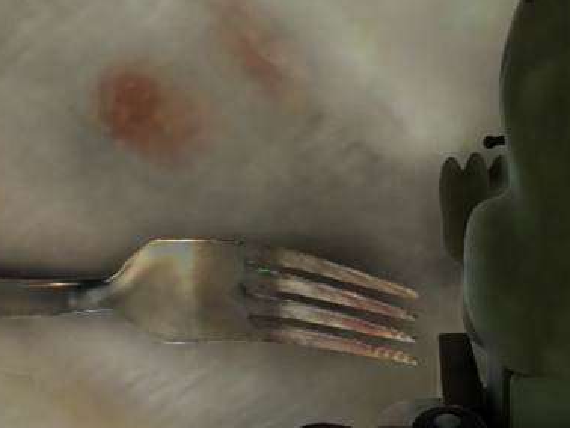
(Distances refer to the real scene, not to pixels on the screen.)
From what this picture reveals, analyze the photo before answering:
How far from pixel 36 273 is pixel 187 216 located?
0.134ft

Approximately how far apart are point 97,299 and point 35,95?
0.160ft

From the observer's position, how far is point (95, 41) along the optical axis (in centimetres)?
18.0

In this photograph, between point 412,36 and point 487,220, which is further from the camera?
point 412,36

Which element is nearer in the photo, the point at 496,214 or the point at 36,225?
the point at 496,214

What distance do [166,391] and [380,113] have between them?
9.0 centimetres

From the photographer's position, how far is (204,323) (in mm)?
191

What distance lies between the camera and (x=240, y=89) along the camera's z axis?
0.177m

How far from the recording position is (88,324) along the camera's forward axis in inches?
7.81

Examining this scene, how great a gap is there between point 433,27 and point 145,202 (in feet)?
0.258

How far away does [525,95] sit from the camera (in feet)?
0.405

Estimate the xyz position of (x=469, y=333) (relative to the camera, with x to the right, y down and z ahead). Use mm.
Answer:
(38, 25, 154)

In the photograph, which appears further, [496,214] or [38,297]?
[38,297]

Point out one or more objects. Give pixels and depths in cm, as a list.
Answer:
- silver fork (208, 297): 19.0 cm

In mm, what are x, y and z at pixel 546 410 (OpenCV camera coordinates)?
(44, 33, 121)

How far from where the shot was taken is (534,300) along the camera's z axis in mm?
118

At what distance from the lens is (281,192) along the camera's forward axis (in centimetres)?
18.2

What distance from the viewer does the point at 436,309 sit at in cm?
18.4
